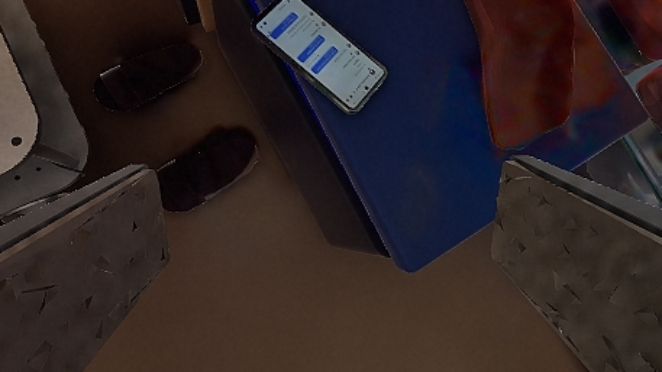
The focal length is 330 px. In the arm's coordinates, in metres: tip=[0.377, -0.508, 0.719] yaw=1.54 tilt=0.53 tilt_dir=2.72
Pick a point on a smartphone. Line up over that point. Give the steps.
Smartphone: at (317, 62)
Where the gripper would land: (261, 229)
Gap right in the image ~ 0.057 m
Gap up in the image ~ 0.197 m
Image right, in the arm's axes = (cos(yaw), sin(yaw)) = (cos(1.54), sin(1.54)) = (0.031, 1.000)
Image up, in the arm's axes = (-sin(yaw), cos(yaw)) = (-1.000, 0.031)
Move = gap right * image right + gap up * image up = 0.057 * (0.031, 1.000) + 0.197 * (-1.000, 0.031) = (-0.195, 0.063) m
Goal = tip + move = (0.377, -0.508) + (-0.195, 0.063) = (0.182, -0.445) m
Distance to move = sqrt((-0.195)**2 + 0.063**2) = 0.205 m
Lined up before moving (within 0.02 m)? 0.205 >= 0.02, so no
